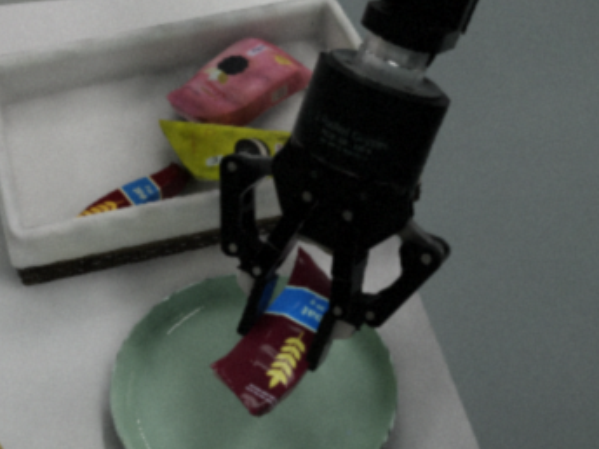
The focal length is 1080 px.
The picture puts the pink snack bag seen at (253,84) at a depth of 34 inches.
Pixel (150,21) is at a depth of 38 inches.
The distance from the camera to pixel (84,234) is 29 inches.
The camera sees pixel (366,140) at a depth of 22 inches.
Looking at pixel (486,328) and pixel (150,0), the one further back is pixel (486,328).
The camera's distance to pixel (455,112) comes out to 78 inches.
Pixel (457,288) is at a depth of 67 inches.
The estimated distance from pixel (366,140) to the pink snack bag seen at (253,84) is 13 inches.
